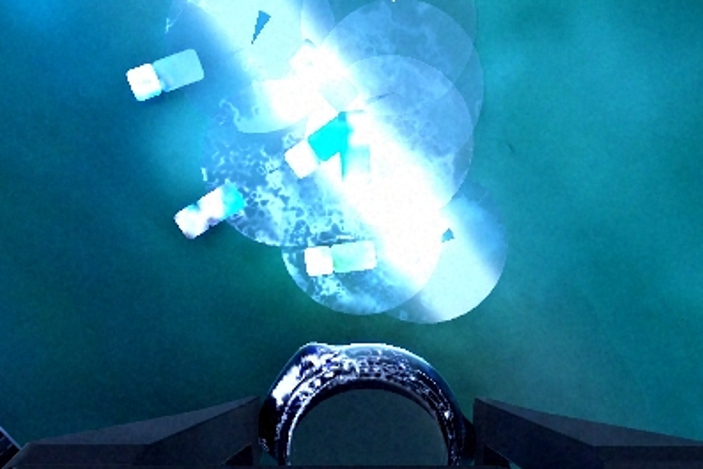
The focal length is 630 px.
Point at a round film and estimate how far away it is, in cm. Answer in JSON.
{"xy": [425, 108], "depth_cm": 16.2}
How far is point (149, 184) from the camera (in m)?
0.17
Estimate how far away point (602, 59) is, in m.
0.16
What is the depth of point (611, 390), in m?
0.19
